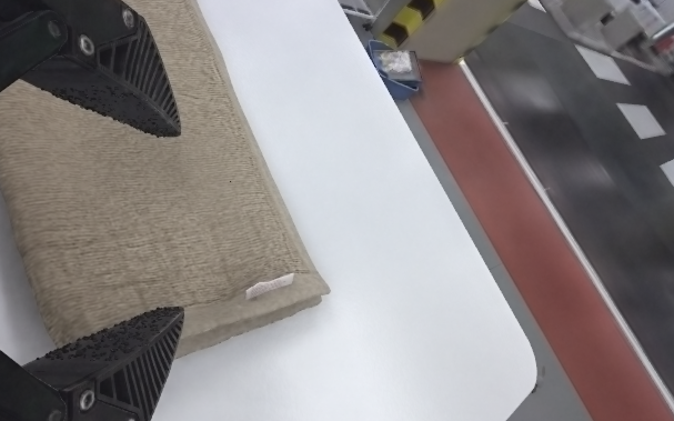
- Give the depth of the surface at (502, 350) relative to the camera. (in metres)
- 0.406 metres
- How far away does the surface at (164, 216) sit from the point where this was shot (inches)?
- 10.3 inches
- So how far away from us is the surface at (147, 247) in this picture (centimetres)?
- 24.5 centimetres
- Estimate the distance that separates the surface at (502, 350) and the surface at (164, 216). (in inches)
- 12.6 inches
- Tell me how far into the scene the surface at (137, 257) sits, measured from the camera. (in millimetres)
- 238 millimetres
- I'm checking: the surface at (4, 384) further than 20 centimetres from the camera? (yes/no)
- no
